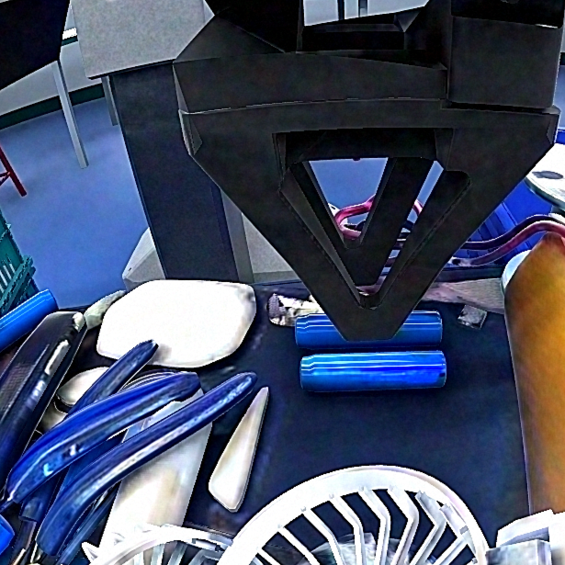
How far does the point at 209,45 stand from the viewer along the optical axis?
0.074 metres

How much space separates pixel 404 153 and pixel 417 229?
24 mm

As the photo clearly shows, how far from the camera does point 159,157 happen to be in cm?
62.8

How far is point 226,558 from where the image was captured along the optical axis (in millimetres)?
95

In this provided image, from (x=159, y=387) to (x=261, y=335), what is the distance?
0.056m

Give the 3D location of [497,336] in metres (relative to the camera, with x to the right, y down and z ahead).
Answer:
(0.089, 0.021, 0.182)

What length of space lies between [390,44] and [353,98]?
50 millimetres

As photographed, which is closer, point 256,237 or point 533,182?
point 533,182

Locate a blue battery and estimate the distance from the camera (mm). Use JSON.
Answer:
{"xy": [413, 372], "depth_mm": 159}

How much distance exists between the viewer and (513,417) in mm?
151

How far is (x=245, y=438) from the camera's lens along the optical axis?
0.157 metres

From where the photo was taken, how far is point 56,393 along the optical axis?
18.6 cm

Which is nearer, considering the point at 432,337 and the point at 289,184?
the point at 289,184

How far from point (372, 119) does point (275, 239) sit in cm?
3.6

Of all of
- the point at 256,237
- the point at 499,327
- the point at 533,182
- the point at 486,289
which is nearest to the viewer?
the point at 533,182

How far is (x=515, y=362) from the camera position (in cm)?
12.0

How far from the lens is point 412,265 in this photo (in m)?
0.109

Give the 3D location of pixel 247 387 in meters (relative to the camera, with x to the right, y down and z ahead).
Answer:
(-0.013, 0.037, 0.165)
